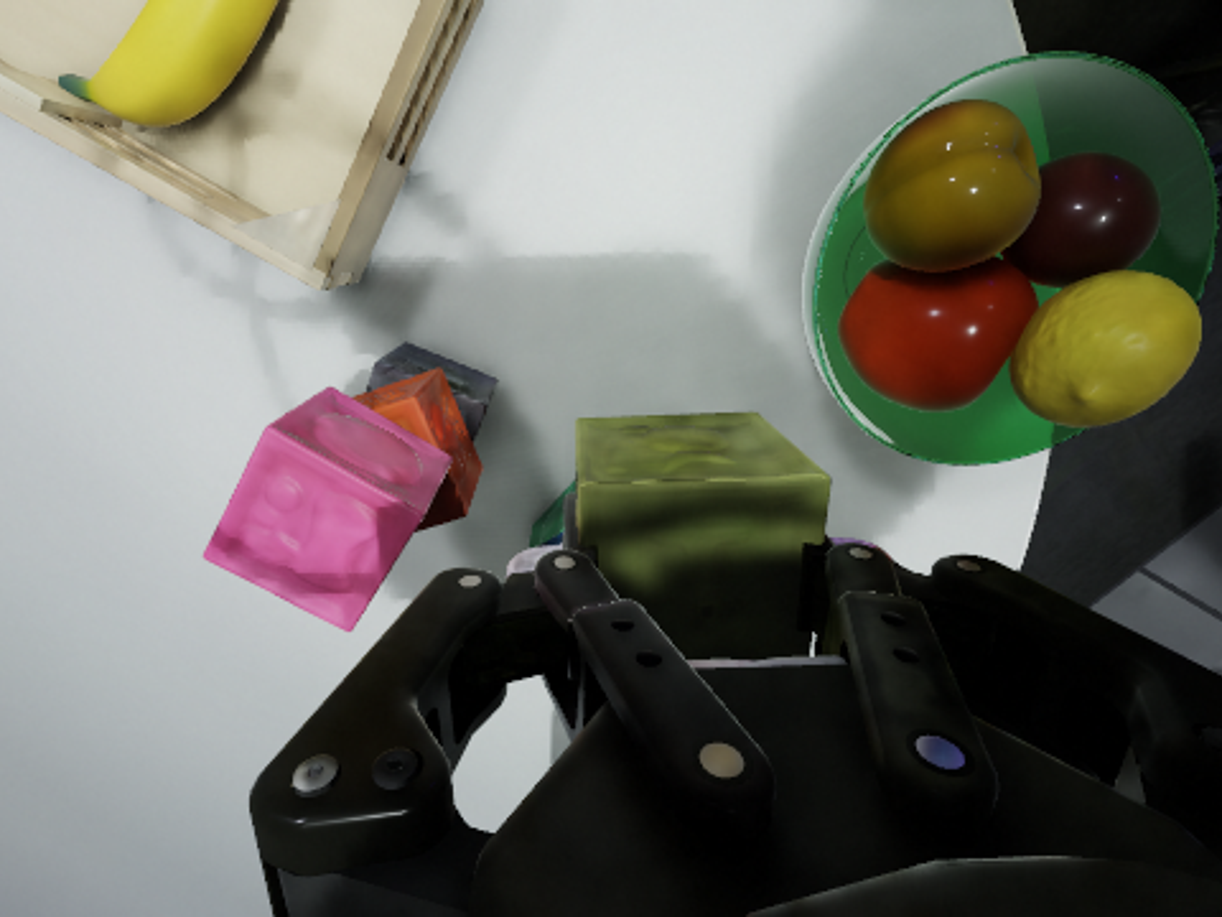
**Question:** Looking at the pink block @ (365, 487), how wide is it? In inches, please. Answer in a sentence.
**Answer:** Measured across, the pink block @ (365, 487) comes to 2.1 inches.

**Question:** Which sits closer to the camera, the pink block @ (365, 487) or the dark gray block @ (479, 393), in this frame? Answer in a sentence.
**Answer:** Of the pink block @ (365, 487) and the dark gray block @ (479, 393), nearest the camera position is the pink block.

